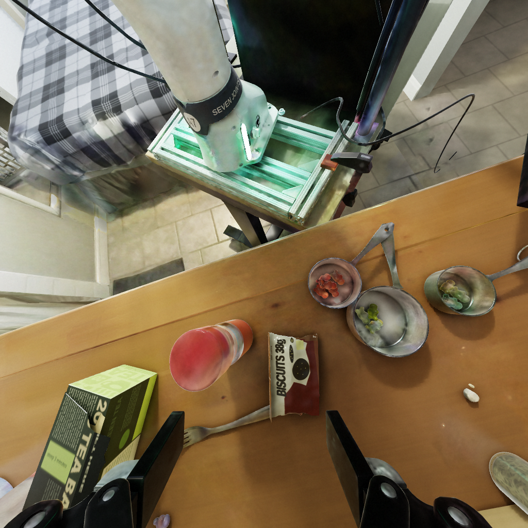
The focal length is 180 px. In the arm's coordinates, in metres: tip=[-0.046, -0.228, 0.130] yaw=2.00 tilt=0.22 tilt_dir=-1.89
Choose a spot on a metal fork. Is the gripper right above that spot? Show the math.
Metal fork: at (263, 414)
Going straight down, the gripper lands at: (274, 358)
Error right in the image ≈ -0.020 m
Error up in the image ≈ -0.080 m
Image right, in the arm's axes = (cos(yaw), sin(yaw)) = (cos(2.00), sin(2.00)) = (-0.416, 0.909)
Image up, in the arm's axes = (-sin(yaw), cos(yaw)) = (-0.909, -0.416)
Move = error right · image right + error up · image up = -0.020 · (-0.416, 0.909) + (-0.080) · (-0.909, -0.416) = (0.081, 0.015) m
Goal = tip + move = (-0.046, -0.228) + (0.081, 0.015) = (0.035, -0.213) m
Length of the move = √(0.081² + 0.015²) = 0.082 m
Lined up (within 0.02 m)? 0.082 ≥ 0.02, so no
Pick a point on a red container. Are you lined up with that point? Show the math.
Red container: at (241, 331)
Going straight down, the gripper lands at: (274, 358)
Error right in the image ≈ -0.042 m
Error up in the image ≈ 0.037 m
Image right, in the arm's axes = (cos(yaw), sin(yaw)) = (cos(2.00), sin(2.00)) = (-0.416, 0.909)
Image up, in the arm's axes = (-sin(yaw), cos(yaw)) = (-0.909, -0.416)
Move = error right · image right + error up · image up = -0.042 · (-0.416, 0.909) + 0.037 · (-0.909, -0.416) = (-0.016, -0.054) m
Goal = tip + move = (-0.046, -0.228) + (-0.016, -0.054) = (-0.062, -0.282) m
Length of the move = √((-0.016)² + (-0.054)²) = 0.056 m
Lined up (within 0.02 m)? 0.056 ≥ 0.02, so no
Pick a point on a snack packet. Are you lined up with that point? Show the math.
Snack packet: at (303, 395)
Going straight down, the gripper lands at: (274, 358)
Error right in the image ≈ 0.037 m
Error up in the image ≈ -0.042 m
Image right, in the arm's axes = (cos(yaw), sin(yaw)) = (cos(2.00), sin(2.00)) = (-0.416, 0.909)
Image up, in the arm's axes = (-sin(yaw), cos(yaw)) = (-0.909, -0.416)
Move = error right · image right + error up · image up = 0.037 · (-0.416, 0.909) + (-0.042) · (-0.909, -0.416) = (0.023, 0.051) m
Goal = tip + move = (-0.046, -0.228) + (0.023, 0.051) = (-0.023, -0.177) m
Length of the move = √(0.023² + 0.051²) = 0.056 m
Lined up (within 0.02 m)? 0.056 ≥ 0.02, so no
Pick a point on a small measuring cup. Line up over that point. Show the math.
Small measuring cup: at (484, 303)
Going straight down, the gripper lands at: (274, 358)
Error right in the image ≈ 0.270 m
Error up in the image ≈ 0.072 m
Image right, in the arm's axes = (cos(yaw), sin(yaw)) = (cos(2.00), sin(2.00)) = (-0.416, 0.909)
Image up, in the arm's axes = (-sin(yaw), cos(yaw)) = (-0.909, -0.416)
Move = error right · image right + error up · image up = 0.270 · (-0.416, 0.909) + 0.072 · (-0.909, -0.416) = (-0.178, 0.215) m
Goal = tip + move = (-0.046, -0.228) + (-0.178, 0.215) = (-0.224, -0.013) m
Length of the move = √((-0.178)² + 0.215²) = 0.279 m
Lined up before moving (within 0.02 m)? 0.279 ≥ 0.02, so no
